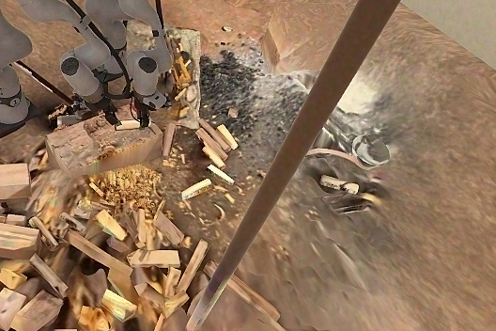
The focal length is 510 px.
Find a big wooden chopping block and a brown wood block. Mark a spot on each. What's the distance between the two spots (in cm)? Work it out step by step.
Big wooden chopping block: pixel (99, 154), depth ≈ 215.0 cm
Brown wood block: pixel (5, 177), depth ≈ 204.3 cm
Gap in the image plane ≈ 35.2 cm
Depth gap = 215.0 - 204.3 = 10.7 cm
Straight-line distance = sqrt(gap in the image plane^2 + depth gap^2) = sqrt(35.2^2 + 10.7^2) = 36.8 cm
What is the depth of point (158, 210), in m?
2.22
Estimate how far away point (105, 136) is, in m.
2.21
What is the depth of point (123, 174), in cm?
225.3
